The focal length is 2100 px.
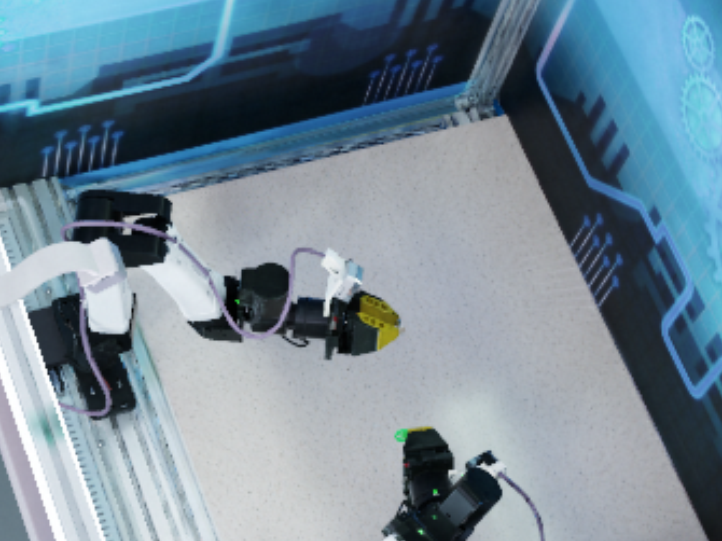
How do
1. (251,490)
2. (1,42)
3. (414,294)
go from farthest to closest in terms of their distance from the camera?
(414,294) → (251,490) → (1,42)

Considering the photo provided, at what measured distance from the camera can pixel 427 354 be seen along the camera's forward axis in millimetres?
3203

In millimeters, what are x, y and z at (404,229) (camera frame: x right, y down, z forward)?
(68, -64, 3299)

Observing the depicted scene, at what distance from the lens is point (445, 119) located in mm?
3438

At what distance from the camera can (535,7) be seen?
324.5 cm

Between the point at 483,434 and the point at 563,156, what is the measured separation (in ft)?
1.525

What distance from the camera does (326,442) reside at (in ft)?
10.173

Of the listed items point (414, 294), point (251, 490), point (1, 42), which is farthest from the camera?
point (414, 294)

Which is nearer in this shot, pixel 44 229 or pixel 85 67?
pixel 85 67

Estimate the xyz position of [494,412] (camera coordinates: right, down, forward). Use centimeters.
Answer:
(20.2, 21.5, 317.8)

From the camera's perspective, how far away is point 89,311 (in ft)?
9.519

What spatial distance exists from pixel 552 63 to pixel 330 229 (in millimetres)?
429

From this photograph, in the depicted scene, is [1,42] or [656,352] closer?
[1,42]

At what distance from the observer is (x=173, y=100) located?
3151 millimetres

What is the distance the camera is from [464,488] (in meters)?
2.667

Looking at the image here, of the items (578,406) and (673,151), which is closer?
(673,151)

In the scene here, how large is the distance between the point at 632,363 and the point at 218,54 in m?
0.794

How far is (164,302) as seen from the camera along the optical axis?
10.360 ft

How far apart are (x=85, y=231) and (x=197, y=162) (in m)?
0.661

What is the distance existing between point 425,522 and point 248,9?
2.614 ft

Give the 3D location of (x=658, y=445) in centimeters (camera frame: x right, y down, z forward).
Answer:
(45.4, 26.6, 320.7)

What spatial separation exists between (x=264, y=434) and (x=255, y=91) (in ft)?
1.746

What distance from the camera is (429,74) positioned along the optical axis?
133.69 inches
